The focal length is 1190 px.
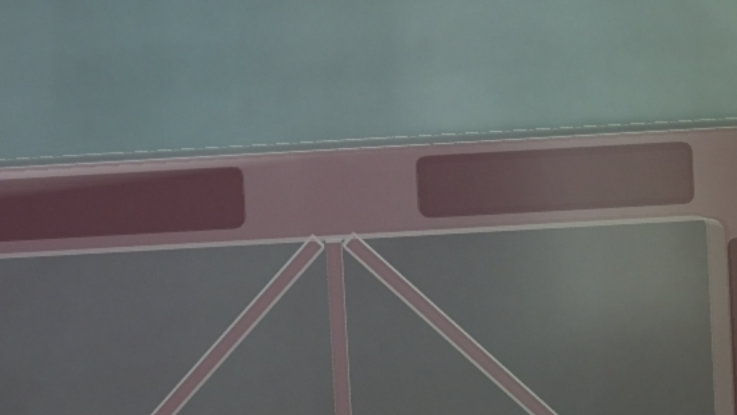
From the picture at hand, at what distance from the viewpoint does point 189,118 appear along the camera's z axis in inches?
3.79

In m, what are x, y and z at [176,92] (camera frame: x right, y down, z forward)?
(-0.016, -0.009, 0.096)

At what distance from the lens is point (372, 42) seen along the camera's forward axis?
0.316 feet

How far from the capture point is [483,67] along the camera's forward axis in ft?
0.318

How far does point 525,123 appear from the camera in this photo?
9.7 cm

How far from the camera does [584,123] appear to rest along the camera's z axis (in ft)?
0.320

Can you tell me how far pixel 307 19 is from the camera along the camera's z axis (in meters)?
0.096

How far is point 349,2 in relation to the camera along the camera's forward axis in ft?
0.315

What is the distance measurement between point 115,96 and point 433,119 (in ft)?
0.085

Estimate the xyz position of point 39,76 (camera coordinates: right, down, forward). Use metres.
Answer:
(-0.027, -0.011, 0.096)

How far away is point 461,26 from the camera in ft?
0.317

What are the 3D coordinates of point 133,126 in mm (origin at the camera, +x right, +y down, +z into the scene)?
(-19, -7, 96)

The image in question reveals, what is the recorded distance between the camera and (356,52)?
9.6 centimetres

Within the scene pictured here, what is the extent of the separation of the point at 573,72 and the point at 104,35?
3.8 centimetres
